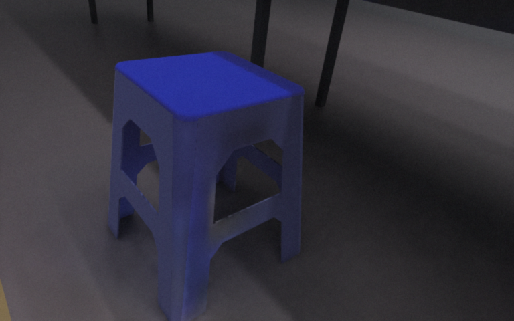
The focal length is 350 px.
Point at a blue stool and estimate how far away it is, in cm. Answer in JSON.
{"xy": [204, 136], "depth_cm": 57.9}
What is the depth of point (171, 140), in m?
0.577
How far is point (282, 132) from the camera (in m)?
0.705
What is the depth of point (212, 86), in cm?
66.1
